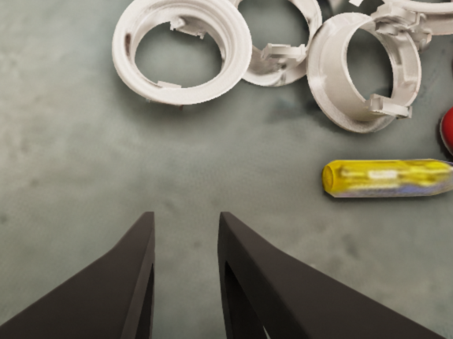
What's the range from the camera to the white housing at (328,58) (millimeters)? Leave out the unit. 208
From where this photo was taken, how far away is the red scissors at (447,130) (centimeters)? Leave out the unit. 22
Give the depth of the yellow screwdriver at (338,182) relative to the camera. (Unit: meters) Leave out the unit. 0.21
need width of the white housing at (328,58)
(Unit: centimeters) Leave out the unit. 6
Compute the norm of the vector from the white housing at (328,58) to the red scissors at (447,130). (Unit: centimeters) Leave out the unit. 8
